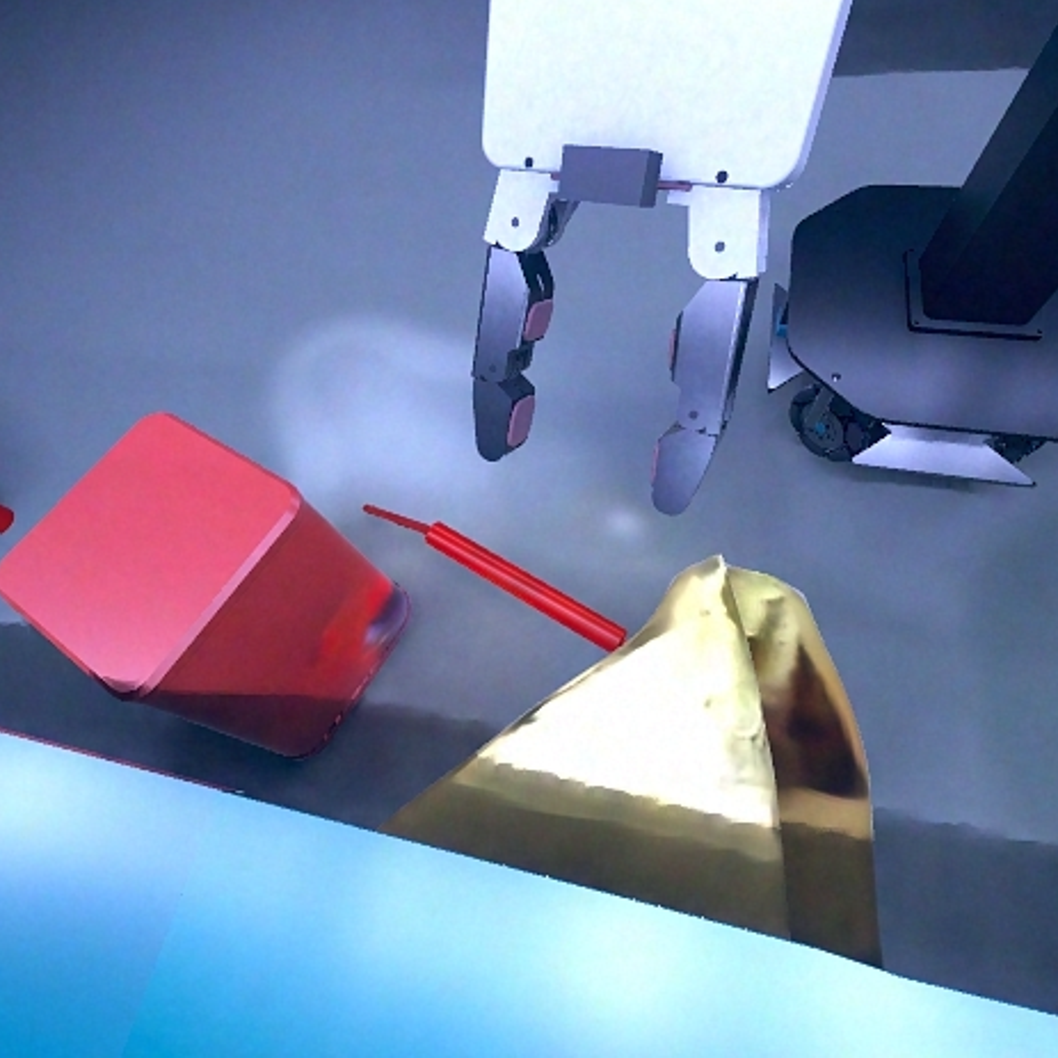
<question>Could you estimate how far the red tapered box located at (266, 579) is from the camera, in inches? Number only.</question>
<answer>29.0</answer>
<question>wondering how long the red tapered box located at (266, 579) is
(Unit: inches) Number only.</question>
<answer>21.1</answer>
